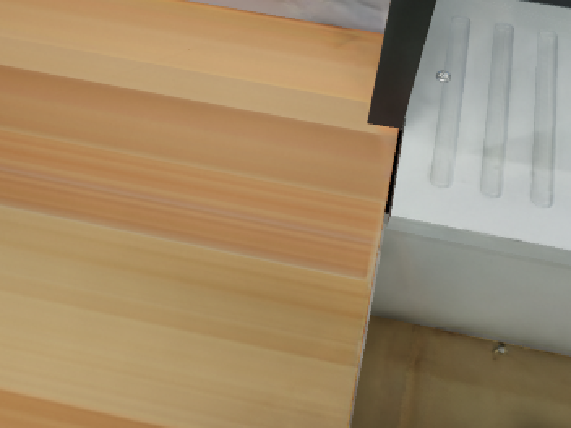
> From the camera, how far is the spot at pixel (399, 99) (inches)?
8.7
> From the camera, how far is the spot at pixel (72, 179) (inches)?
8.8
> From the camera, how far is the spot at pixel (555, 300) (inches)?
9.9
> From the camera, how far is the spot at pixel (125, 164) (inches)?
8.9
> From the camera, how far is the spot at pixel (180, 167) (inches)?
8.8
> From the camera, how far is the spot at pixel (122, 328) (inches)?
7.7
